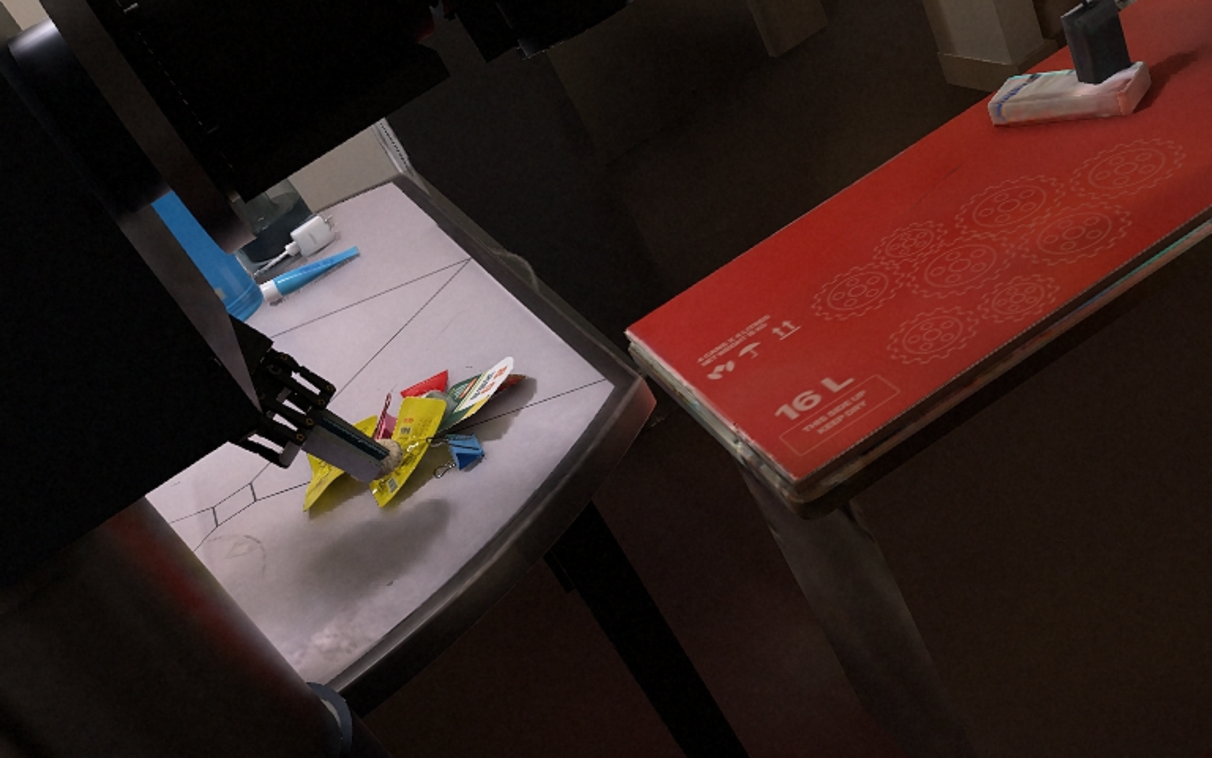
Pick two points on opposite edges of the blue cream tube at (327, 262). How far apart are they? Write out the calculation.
Real size: about 12.2 cm
Endpoints: (277, 288), (358, 248)
Size in pixels = sqrt((358 - 277)^2 + (288 - 248)^2) = 90 px
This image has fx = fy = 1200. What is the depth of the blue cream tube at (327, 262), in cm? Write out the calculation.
Distance = focal length * real size / size in pixels = 1200 * 12.2 / 90 = 162.7 cm
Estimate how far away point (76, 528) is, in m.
0.513
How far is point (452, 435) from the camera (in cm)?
108.9
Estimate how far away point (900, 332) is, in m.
1.064
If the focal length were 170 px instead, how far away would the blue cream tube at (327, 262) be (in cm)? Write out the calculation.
Distance = focal length * real size / size in pixels = 170 * 12.2 / 90 = 23.0 cm
